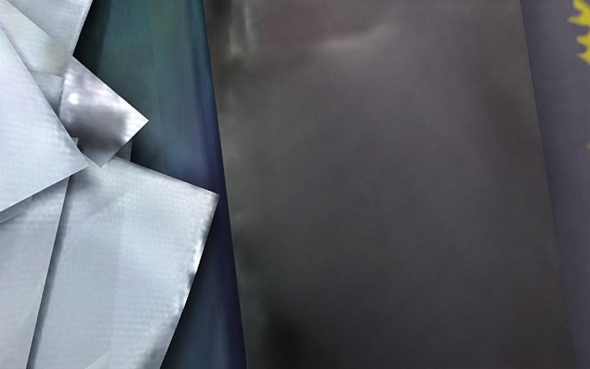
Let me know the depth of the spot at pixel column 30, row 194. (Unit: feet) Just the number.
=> 1.5
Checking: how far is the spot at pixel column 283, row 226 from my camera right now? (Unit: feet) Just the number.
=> 4.3
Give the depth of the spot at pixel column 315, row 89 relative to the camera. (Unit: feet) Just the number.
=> 4.4
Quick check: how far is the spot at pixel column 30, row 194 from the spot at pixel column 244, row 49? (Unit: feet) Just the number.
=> 3.0
